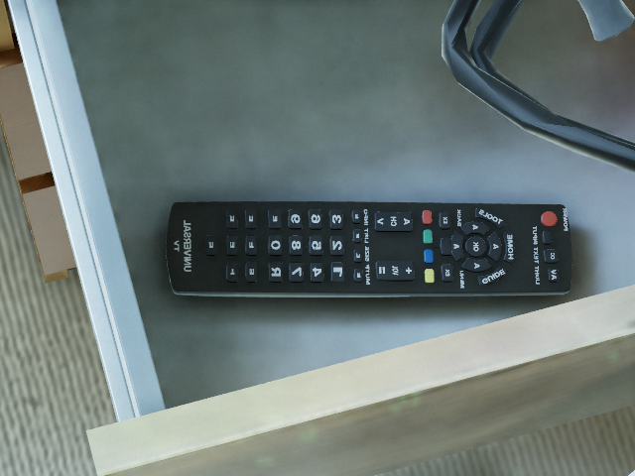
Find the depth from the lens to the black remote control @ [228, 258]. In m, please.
1.16
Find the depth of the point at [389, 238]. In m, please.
1.17
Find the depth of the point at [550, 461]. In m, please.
1.70
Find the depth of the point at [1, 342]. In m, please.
1.71
